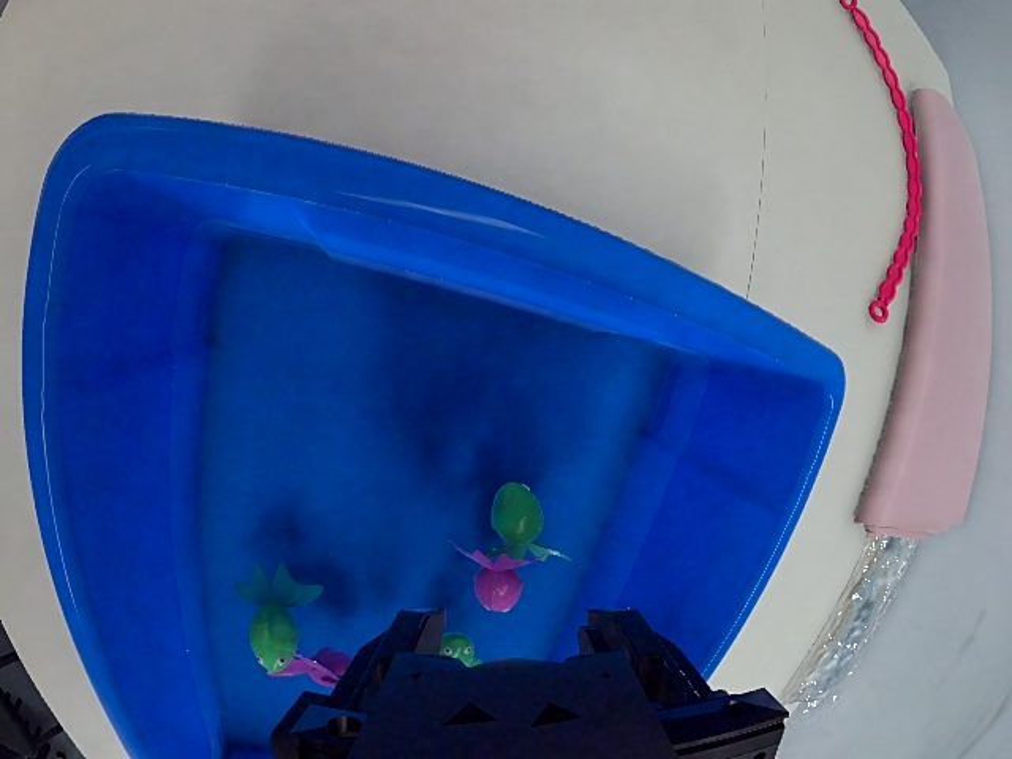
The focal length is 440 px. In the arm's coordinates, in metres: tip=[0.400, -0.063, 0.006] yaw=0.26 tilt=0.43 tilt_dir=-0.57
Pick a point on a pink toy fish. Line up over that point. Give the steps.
Pink toy fish: at (492, 593)
Going straight down, the gripper lands at: (501, 600)
Error right in the image ~ -0.003 m
Error up in the image ~ 0.004 m
Image right, in the arm's axes = (cos(yaw), sin(yaw)) = (cos(0.26), sin(0.26)) = (0.966, 0.257)
Image up, in the arm's axes = (-sin(yaw), cos(yaw)) = (-0.257, 0.966)
Move = error right * image right + error up * image up = -0.003 * (0.966, 0.257) + 0.004 * (-0.257, 0.966) = (-0.004, 0.003) m
Target = tip + move = (0.400, -0.063) + (-0.004, 0.003) = (0.396, -0.060) m
Length of the move = sqrt((-0.004)**2 + 0.003**2) = 0.005 m
Lined up already (within 0.02 m)? 0.005 < 0.02, so yes
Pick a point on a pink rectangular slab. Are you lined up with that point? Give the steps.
Pink rectangular slab: at (941, 472)
Going straight down, the gripper lands at: (501, 600)
Error right in the image ~ 0.409 m
Error up in the image ~ -0.031 m (measured parallel to the ground, though from here the point appears above the landing spot)
Image right, in the arm's axes = (cos(yaw), sin(yaw)) = (cos(0.26), sin(0.26)) = (0.966, 0.257)
Image up, in the arm's axes = (-sin(yaw), cos(yaw)) = (-0.257, 0.966)
Move = error right * image right + error up * image up = 0.409 * (0.966, 0.257) + (-0.031) * (-0.257, 0.966) = (0.403, 0.075) m
Target = tip + move = (0.400, -0.063) + (0.403, 0.075) = (0.803, 0.012) m
Length of the move = sqrt(0.403**2 + 0.075**2) = 0.410 m
Lined up (within 0.02 m)? 0.410 >= 0.02, so no
